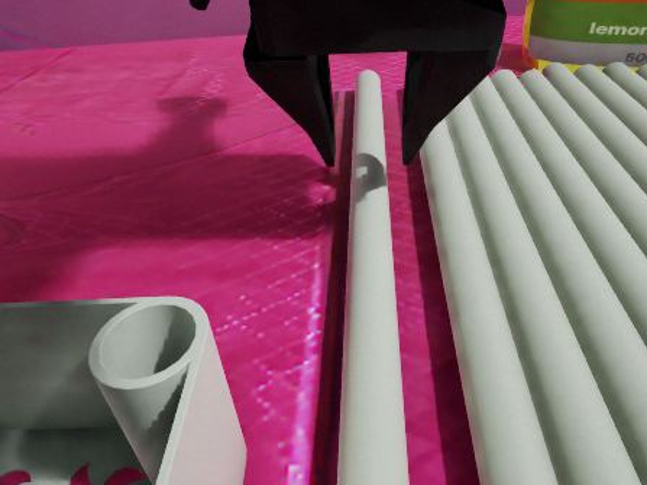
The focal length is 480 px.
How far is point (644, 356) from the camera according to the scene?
0.443ft

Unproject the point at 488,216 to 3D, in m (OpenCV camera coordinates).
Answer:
(0.066, -0.011, 0.193)

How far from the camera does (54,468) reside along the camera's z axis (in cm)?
13.8

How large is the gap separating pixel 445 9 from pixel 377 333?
0.095 m

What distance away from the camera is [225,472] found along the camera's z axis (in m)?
0.116

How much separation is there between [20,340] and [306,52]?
108mm

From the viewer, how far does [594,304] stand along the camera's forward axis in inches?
5.92

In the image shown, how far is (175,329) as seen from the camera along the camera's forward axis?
11.8 centimetres

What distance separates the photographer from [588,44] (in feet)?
1.008

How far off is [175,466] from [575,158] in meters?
0.219

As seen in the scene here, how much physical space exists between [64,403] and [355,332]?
0.085m

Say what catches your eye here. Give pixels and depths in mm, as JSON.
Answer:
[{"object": "white plastic tube", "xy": [364, 375], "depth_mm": 136}]

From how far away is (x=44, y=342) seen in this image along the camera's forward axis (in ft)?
0.404

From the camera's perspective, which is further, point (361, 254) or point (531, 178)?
point (531, 178)

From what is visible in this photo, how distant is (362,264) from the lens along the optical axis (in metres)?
0.172

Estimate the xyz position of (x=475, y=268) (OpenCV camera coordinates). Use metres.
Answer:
(0.052, 0.009, 0.166)

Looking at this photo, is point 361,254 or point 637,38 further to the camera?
point 637,38

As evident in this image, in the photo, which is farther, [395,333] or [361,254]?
[361,254]
